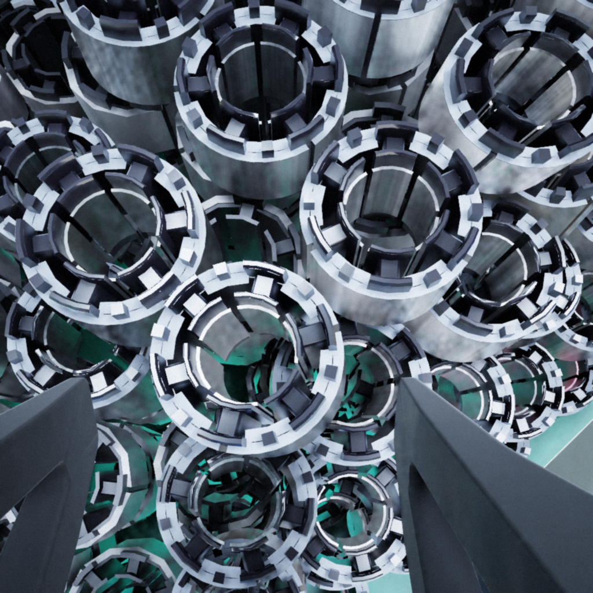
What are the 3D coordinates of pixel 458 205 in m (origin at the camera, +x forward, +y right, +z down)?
(0.139, 0.035, -0.019)

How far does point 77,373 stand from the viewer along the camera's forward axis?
152mm

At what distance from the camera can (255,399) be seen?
9.78 inches

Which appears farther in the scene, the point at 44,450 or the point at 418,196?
the point at 418,196

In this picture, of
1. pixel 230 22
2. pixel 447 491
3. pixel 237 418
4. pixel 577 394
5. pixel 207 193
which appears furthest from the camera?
pixel 577 394

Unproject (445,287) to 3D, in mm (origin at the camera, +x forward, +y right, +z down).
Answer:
(133, 30, -2)

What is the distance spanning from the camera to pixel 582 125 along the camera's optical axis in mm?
146

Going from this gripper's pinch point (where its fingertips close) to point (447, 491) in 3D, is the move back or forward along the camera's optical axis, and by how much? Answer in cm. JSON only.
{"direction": "back", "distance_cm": 3.5}

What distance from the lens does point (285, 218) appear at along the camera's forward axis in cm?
16.7

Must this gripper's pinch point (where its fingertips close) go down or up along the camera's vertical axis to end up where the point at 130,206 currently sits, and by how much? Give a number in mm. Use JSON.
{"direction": "up", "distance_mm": 39}

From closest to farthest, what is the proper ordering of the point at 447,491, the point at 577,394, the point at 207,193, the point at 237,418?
the point at 447,491 < the point at 237,418 < the point at 207,193 < the point at 577,394

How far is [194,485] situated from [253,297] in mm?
51

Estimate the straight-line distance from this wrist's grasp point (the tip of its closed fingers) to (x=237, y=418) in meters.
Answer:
0.01

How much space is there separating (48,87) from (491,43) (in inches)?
5.58

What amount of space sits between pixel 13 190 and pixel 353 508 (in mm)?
164

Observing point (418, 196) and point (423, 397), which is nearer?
point (423, 397)

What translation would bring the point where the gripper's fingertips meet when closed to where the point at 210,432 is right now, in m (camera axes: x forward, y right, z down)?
(0.004, -0.007, 0.005)

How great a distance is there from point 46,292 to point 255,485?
8.5 cm

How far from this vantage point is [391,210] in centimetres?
15.4

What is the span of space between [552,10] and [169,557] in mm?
195

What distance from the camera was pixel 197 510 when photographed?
0.492 ft

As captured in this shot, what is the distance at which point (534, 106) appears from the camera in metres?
0.16

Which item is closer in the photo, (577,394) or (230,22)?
(230,22)

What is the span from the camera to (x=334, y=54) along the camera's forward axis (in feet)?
0.44

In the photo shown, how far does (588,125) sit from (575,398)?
147mm

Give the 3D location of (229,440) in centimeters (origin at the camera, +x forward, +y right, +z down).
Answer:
(11.6, -1.2, 2.6)

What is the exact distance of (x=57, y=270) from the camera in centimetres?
13.8
